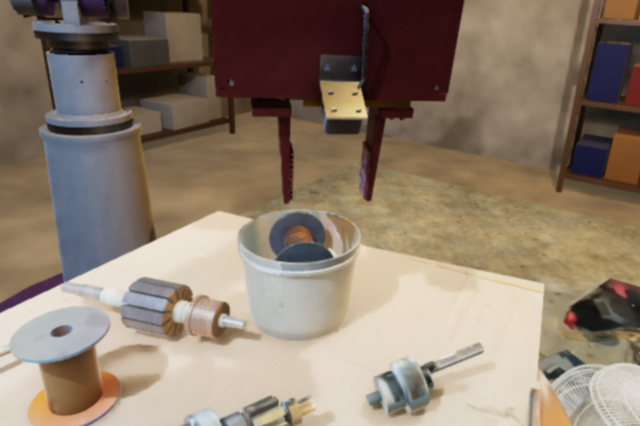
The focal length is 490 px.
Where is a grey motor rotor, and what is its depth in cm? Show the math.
Pixel: (149, 295)
Endpoints: (148, 332), (159, 279)
Size in the image = sqrt((159 - 148)^2 + (332 - 279)^2) = 54 px
True size ≈ 4.6 cm
Distance = focal length * true size / size in the image = 490 * 4.6 / 54 = 41.7 cm
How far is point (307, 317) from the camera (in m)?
0.43
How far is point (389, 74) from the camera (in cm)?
33.6
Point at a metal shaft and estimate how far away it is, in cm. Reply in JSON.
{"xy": [406, 381], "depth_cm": 35.6}
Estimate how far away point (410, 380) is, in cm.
35.7
